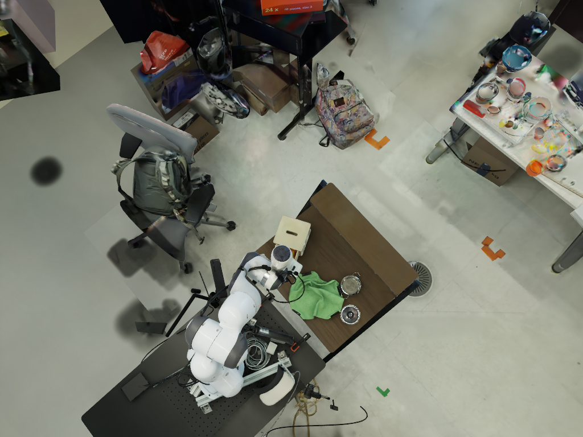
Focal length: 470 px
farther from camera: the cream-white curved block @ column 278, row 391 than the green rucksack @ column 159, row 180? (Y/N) N
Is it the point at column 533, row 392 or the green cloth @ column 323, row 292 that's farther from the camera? the point at column 533, row 392
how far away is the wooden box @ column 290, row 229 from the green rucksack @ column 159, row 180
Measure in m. ~0.74 m
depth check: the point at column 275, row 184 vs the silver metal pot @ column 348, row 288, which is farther the point at column 275, row 184
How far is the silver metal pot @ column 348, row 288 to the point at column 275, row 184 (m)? ~1.18 m
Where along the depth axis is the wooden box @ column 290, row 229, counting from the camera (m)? ~2.31 m
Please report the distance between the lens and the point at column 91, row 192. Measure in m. ~3.31 m
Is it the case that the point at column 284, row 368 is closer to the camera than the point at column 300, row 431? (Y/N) Y
